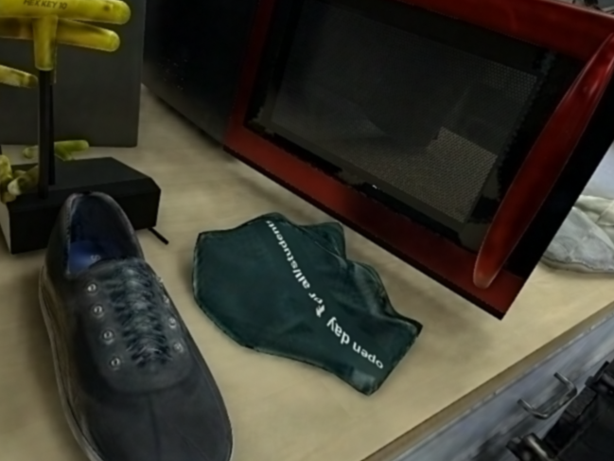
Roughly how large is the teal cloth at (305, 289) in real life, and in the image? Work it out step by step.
True span ~ 20.8 cm
Opposite edges: (195, 246), (418, 335)
Span in the image = sqrt((418 - 195)**2 + (335 - 246)**2) = 240 px
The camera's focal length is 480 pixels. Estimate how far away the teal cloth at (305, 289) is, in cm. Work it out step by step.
Depth = focal length * true span / span in the image = 480 * 20.8 / 240 = 41.6 cm
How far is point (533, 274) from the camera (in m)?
0.604
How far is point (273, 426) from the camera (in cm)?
32.0
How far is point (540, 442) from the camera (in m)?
0.459
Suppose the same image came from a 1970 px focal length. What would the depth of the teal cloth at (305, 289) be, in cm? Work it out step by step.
Depth = focal length * true span / span in the image = 1970 * 20.8 / 240 = 170.7 cm
